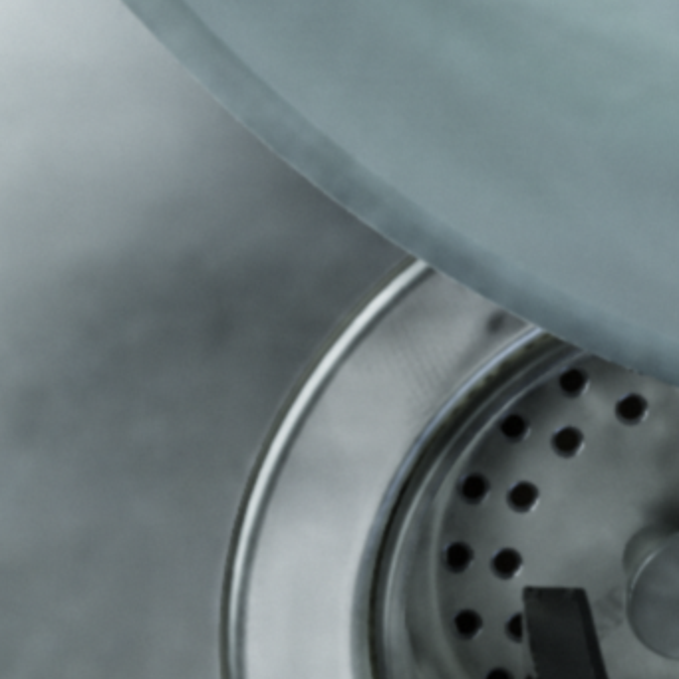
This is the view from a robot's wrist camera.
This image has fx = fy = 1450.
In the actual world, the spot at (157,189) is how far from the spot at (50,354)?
Around 22 mm.
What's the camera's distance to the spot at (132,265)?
Close to 162 mm.
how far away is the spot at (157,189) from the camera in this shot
It's about 160 mm away.
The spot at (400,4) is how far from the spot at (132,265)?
Best guess: 44 mm.
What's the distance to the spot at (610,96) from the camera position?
145 mm, roughly.
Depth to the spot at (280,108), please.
Somewhere near 91 mm.
